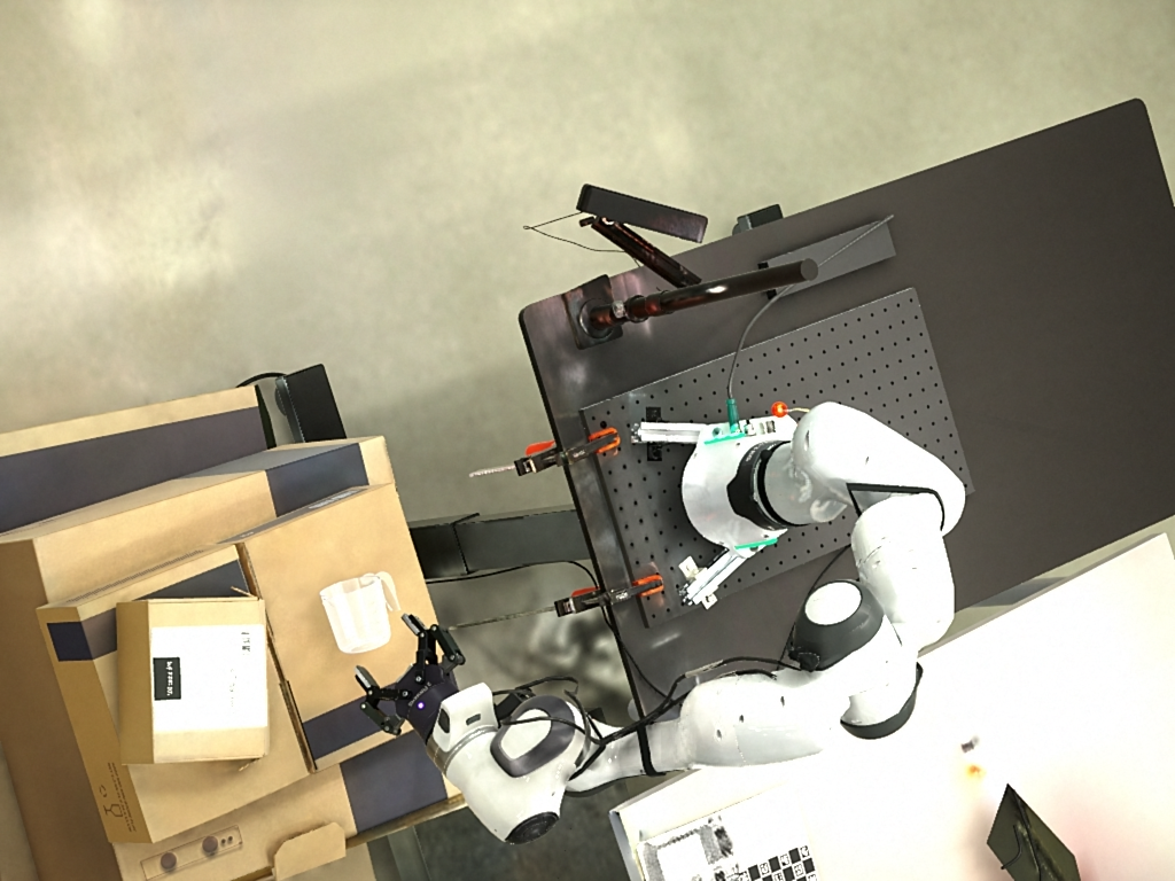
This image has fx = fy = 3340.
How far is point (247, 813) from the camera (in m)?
4.382
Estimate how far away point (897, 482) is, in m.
4.205
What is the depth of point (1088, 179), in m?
5.024
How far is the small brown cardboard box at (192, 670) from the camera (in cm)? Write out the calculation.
Physical span ≈ 20.0 cm
Opposite edges: (190, 598), (195, 761)
Apparent span = √((195 - 190)² + (761 - 598)²) = 163 px
Depth = focal length × physical span / apparent span = 3340 × 20.0 / 163 = 409.8 cm
